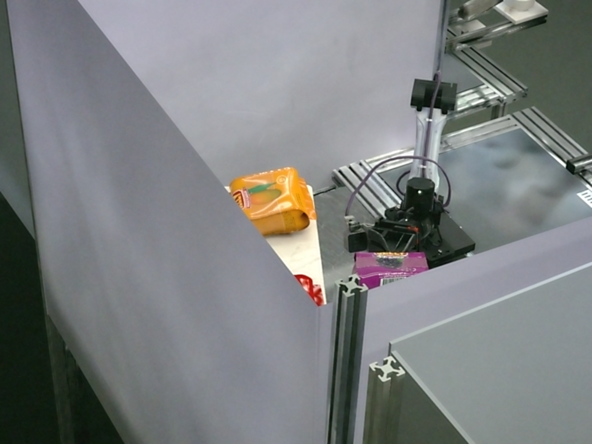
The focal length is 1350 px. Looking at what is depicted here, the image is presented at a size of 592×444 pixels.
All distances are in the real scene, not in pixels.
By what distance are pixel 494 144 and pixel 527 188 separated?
7.08 inches

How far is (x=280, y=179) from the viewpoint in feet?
8.482

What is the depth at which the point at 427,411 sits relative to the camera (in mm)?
1489

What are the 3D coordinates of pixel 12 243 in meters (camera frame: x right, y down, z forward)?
(-0.880, 0.068, 4.201)

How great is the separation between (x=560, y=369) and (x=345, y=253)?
4.330 feet

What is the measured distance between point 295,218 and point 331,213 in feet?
2.079

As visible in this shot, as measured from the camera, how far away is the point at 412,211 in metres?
2.684

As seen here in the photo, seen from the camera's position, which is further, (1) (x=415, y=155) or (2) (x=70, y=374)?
(2) (x=70, y=374)

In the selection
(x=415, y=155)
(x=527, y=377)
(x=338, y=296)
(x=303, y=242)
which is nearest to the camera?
(x=338, y=296)

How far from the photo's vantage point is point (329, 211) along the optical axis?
316.2cm

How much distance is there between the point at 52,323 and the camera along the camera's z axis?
3157mm

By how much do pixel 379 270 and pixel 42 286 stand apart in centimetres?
99.0

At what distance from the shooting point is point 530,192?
3.229 metres

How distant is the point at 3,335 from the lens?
12.779 feet

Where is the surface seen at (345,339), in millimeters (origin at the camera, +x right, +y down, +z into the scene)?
(59, 140, 1619)

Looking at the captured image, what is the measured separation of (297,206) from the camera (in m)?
2.523

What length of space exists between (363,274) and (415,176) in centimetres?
36.6

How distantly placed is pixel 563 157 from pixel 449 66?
46.2 centimetres

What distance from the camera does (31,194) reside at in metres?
2.930

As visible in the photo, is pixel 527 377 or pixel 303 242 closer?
pixel 527 377

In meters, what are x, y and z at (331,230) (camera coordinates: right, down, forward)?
(0.081, 0.020, 3.108)

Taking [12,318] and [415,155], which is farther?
[12,318]

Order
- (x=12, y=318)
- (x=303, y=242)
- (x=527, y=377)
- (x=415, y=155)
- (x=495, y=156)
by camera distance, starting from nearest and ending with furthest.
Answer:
(x=527, y=377)
(x=303, y=242)
(x=415, y=155)
(x=495, y=156)
(x=12, y=318)
